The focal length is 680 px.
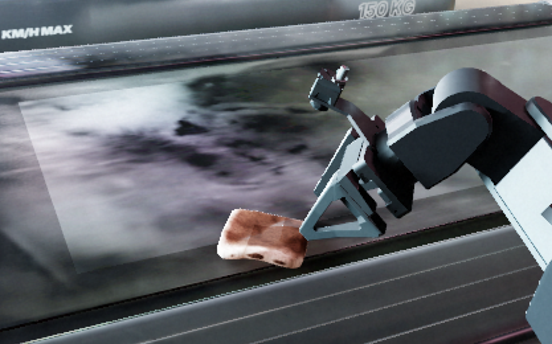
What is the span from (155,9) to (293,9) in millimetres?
400

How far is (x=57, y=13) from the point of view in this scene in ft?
5.527

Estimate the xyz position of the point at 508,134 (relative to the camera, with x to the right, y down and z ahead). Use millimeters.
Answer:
(190, -31, 563)

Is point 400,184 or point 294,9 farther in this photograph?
point 294,9

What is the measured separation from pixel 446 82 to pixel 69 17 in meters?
1.327

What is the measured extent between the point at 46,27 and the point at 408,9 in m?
1.070

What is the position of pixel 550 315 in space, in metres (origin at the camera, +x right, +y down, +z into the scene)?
(0.192, 0.101, 0.483)

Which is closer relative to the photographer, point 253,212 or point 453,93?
point 453,93

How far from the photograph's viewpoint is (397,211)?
594 millimetres

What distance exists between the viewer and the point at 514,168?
561 millimetres

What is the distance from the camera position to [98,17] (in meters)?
1.728

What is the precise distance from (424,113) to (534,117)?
0.091 m

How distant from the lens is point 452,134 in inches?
22.21

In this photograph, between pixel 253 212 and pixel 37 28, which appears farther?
pixel 37 28

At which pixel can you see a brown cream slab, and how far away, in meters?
(283, 244), 0.704 meters

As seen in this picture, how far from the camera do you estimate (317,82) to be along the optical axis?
597mm

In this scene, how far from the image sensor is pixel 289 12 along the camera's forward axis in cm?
194.4

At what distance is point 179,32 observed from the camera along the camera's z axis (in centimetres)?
183.0
